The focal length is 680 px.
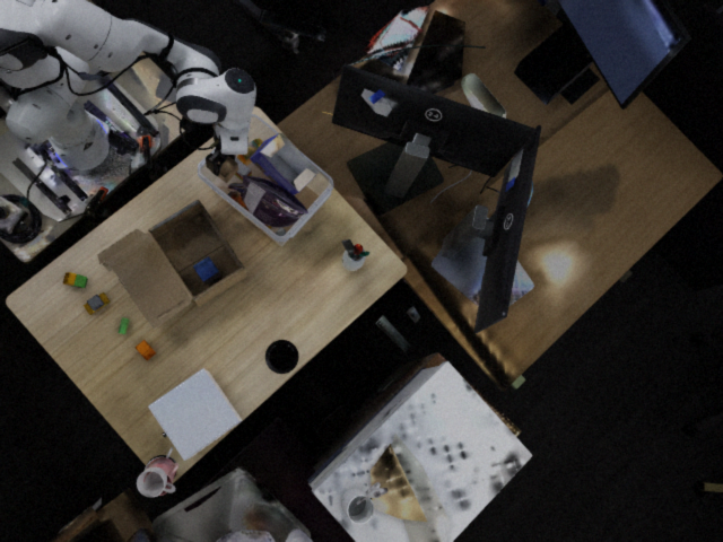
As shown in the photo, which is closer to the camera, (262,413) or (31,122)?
(31,122)

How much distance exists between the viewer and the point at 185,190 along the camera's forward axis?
1980 millimetres

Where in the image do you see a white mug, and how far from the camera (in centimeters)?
(151,489), 161.2 centimeters

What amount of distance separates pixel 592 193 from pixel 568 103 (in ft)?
1.108

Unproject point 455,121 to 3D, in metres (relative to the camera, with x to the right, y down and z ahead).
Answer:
(0.248, -0.393, 1.794)

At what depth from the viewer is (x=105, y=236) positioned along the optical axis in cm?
192.4

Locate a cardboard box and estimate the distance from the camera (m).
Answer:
(196,237), 1.951 m

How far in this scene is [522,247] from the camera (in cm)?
218.4

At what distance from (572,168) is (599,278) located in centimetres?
37.4

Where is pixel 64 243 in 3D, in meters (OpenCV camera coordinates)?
(-1.148, -0.107, 2.642)

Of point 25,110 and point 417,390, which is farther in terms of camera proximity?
point 417,390

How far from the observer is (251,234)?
6.488 ft

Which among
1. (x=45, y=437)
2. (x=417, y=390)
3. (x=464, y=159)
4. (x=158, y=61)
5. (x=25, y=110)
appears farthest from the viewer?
(x=158, y=61)

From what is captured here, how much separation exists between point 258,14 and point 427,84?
627mm

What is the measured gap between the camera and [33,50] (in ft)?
4.339

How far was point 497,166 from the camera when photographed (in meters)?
1.995

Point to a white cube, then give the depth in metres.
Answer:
(197, 420), 1.699 metres

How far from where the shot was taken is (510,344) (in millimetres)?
2114

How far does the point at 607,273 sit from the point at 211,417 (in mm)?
1317

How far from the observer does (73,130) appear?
5.772 feet
